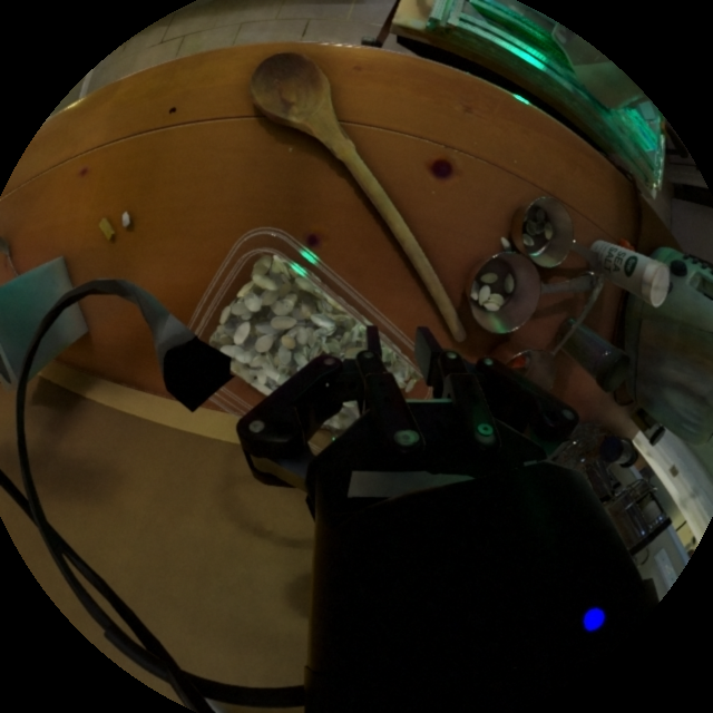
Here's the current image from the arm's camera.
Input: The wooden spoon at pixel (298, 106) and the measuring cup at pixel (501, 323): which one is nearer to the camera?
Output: The wooden spoon
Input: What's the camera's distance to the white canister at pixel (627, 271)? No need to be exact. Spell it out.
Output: Fifteen centimetres
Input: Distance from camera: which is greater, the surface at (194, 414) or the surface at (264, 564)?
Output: The surface at (194, 414)
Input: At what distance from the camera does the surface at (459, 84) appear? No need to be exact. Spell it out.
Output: Thirteen centimetres
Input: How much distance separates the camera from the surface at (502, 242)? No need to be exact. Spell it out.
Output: Twenty centimetres
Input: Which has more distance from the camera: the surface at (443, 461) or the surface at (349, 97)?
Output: The surface at (349, 97)
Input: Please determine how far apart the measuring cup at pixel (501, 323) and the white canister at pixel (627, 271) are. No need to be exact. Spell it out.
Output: Fourteen centimetres
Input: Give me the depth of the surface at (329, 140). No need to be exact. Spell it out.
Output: Fifteen centimetres
